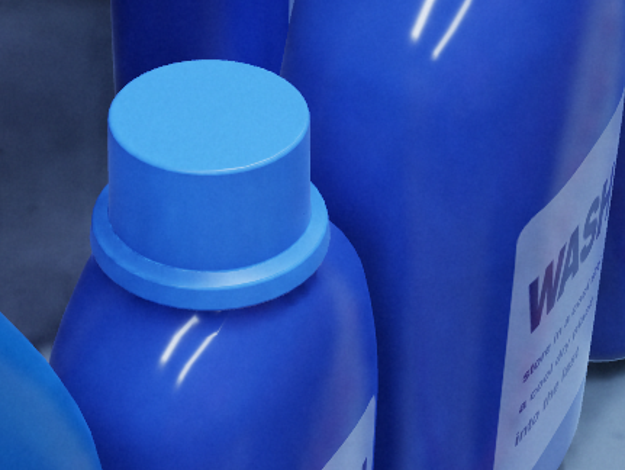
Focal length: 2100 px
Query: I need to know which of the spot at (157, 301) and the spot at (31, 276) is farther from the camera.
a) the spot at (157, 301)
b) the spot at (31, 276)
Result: b
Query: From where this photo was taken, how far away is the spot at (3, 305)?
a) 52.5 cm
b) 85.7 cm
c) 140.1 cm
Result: a
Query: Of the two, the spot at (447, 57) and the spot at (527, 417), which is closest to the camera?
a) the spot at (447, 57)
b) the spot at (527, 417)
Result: a
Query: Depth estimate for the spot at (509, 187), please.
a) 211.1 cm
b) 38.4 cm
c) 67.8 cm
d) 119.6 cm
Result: b
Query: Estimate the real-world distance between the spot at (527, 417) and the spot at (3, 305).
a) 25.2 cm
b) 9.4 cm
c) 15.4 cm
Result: c
